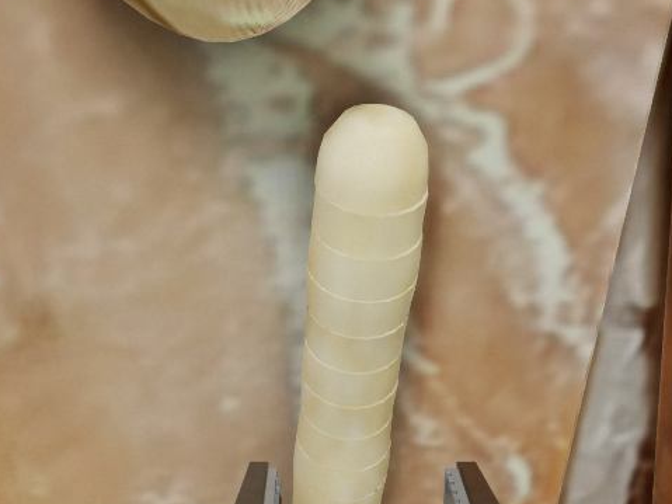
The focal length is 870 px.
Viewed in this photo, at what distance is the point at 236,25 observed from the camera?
152 mm

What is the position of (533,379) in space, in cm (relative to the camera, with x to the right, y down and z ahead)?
(5.5, 3.6, 24.4)

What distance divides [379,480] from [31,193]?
0.115m

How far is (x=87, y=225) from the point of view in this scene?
0.203m

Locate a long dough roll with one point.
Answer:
[310, 473]

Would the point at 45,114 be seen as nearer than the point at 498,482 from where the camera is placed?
Yes

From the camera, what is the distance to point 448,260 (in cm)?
21.8

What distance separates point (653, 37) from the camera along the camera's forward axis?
7.50 inches

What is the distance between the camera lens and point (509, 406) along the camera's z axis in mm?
249

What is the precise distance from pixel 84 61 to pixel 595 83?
0.112 meters

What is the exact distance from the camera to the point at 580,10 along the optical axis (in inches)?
7.30

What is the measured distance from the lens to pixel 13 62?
0.589 ft

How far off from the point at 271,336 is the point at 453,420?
0.202 feet

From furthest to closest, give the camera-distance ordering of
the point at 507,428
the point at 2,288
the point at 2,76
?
the point at 507,428 → the point at 2,288 → the point at 2,76

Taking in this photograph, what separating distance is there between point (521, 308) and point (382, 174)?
72 millimetres

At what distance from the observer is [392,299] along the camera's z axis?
0.636 feet

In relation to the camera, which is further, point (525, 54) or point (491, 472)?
point (491, 472)

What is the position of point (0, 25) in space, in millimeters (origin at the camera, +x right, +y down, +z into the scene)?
(-68, -46, 175)
